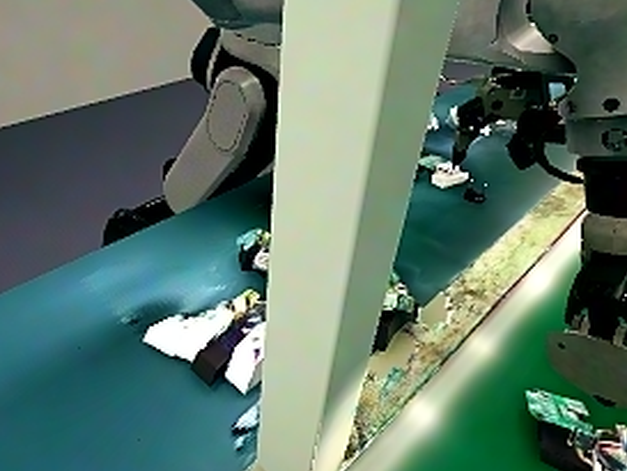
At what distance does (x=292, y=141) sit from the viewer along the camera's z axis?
0.645ft

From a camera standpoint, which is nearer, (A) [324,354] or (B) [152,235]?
(A) [324,354]

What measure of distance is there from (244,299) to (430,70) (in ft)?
1.114

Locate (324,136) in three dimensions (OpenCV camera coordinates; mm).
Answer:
(-2, -40, 186)

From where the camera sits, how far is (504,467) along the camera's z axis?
0.402 metres

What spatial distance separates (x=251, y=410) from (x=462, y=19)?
0.334 meters

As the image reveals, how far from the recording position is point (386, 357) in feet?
1.527

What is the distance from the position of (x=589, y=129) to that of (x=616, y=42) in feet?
0.169

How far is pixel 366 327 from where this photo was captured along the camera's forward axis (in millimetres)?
259

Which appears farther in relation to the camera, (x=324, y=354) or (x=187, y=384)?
(x=187, y=384)

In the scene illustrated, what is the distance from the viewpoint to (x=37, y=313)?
42.6 cm

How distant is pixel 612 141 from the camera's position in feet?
1.001

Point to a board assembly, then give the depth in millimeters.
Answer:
(600, 460), 398 millimeters

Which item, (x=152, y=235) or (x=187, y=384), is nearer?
(x=187, y=384)

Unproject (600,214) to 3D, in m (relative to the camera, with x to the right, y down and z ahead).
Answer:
(0.157, -0.013, 0.334)

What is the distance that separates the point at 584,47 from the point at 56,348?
47.2 centimetres

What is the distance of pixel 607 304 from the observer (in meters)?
0.316

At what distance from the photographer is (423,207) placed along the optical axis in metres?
0.724
